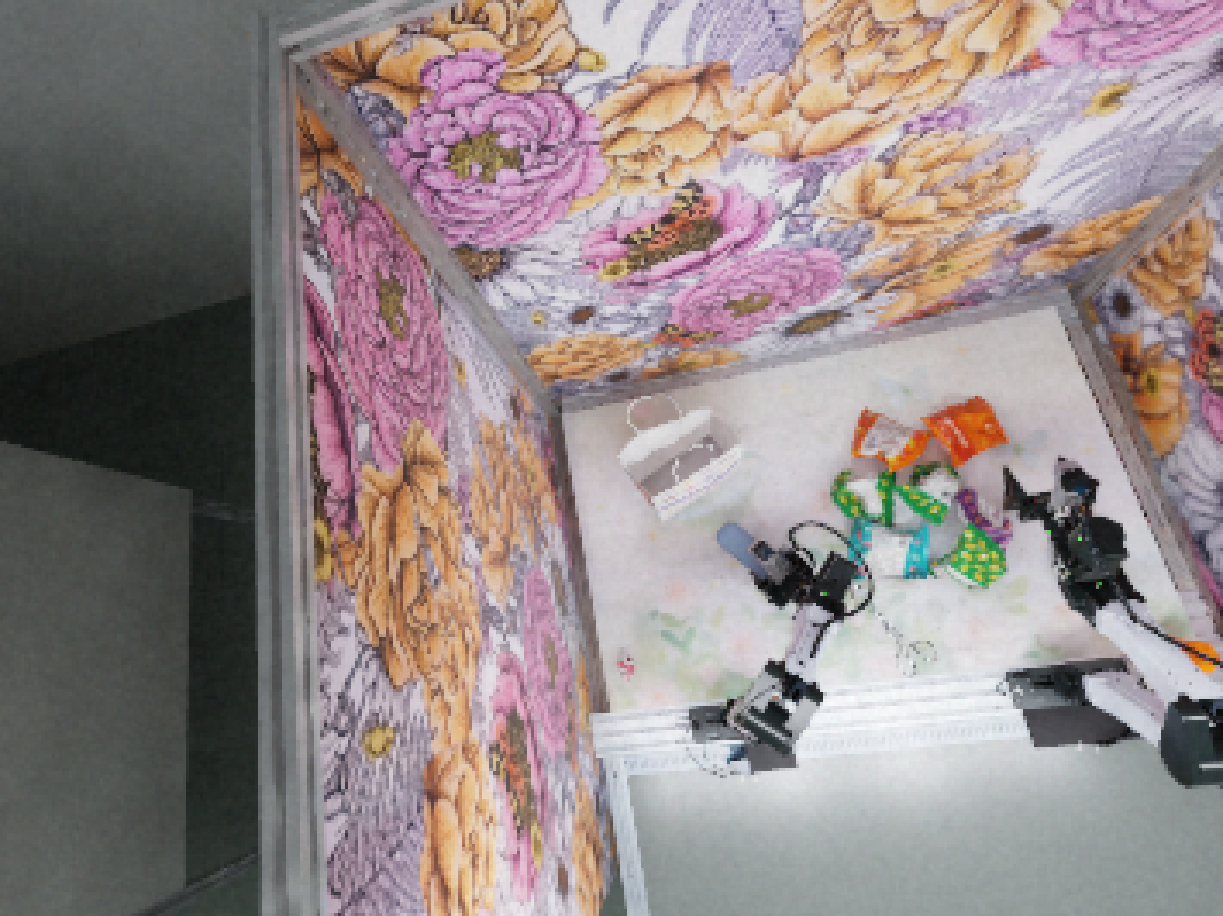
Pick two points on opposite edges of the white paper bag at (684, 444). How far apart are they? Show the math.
Real span ≈ 24.3 cm
Opposite edges: (633, 479), (722, 420)
Apparent span = √((722 − 633)² + (479 − 420)²) = 107 px
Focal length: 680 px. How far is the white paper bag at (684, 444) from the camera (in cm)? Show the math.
Depth = focal length × real span / apparent span = 680 × 24.3 / 107 = 154.4 cm
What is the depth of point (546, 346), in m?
1.410
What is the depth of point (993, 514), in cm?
133.2
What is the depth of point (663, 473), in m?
1.595
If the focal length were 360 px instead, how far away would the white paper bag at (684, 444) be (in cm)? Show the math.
Depth = focal length × real span / apparent span = 360 × 24.3 / 107 = 81.8 cm
